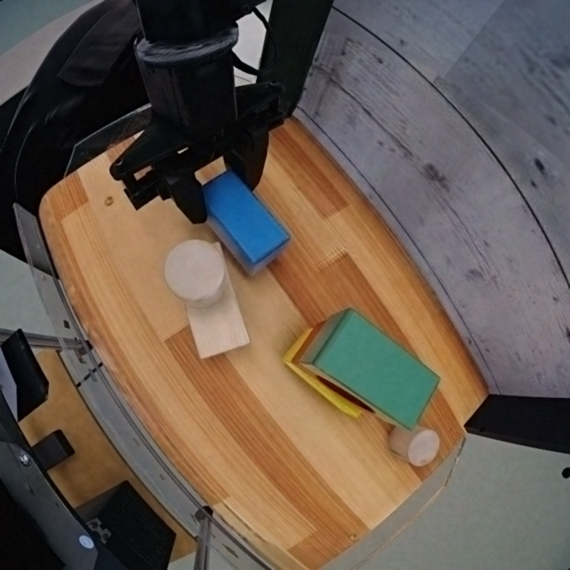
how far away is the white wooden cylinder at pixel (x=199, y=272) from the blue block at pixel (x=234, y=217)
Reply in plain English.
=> Roughly 5.3 cm in a straight line.
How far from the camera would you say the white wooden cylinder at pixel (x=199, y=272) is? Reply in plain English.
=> Maybe 12.7 cm.
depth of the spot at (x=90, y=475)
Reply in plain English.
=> Depth: 42.9 cm.
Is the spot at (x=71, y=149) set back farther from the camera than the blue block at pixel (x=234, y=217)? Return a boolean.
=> true
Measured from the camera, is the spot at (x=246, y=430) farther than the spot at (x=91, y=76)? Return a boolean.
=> false
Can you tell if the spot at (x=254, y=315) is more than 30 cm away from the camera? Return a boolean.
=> false
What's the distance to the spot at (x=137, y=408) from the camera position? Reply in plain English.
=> The depth is 17.3 cm.
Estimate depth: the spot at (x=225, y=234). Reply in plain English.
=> Maybe 17.1 cm.
